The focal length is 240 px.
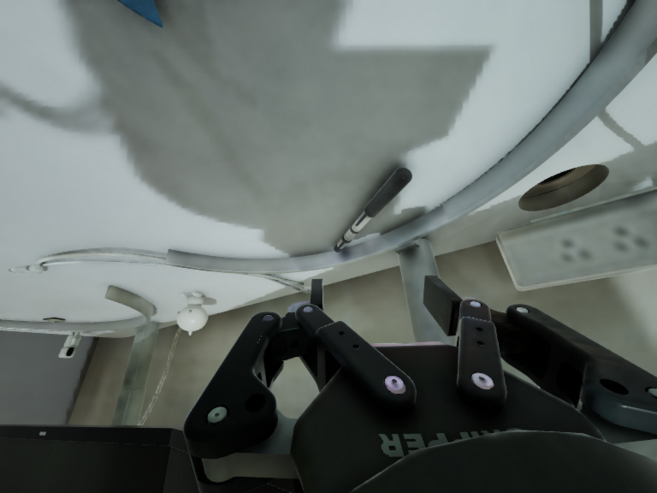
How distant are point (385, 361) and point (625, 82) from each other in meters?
0.177

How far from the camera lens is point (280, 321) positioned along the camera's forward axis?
11.2 cm

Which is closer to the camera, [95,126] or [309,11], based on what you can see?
[309,11]

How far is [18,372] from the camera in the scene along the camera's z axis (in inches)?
31.72

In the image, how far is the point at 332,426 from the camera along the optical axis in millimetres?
65

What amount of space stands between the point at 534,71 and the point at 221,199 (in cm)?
22.8

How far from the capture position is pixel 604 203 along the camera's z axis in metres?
0.237

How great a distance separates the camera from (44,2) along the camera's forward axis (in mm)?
100

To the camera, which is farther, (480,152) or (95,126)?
(480,152)

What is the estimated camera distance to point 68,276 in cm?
34.0

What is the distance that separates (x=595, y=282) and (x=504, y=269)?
81 millimetres

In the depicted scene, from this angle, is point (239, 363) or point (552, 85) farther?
point (552, 85)

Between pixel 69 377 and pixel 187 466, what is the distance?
1052 mm

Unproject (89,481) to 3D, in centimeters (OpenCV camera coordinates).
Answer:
(-32.4, 31.8, 33.0)

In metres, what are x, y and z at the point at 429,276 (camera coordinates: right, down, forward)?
(0.066, 0.020, 0.159)

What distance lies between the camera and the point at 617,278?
257 mm

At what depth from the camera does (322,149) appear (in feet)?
0.563
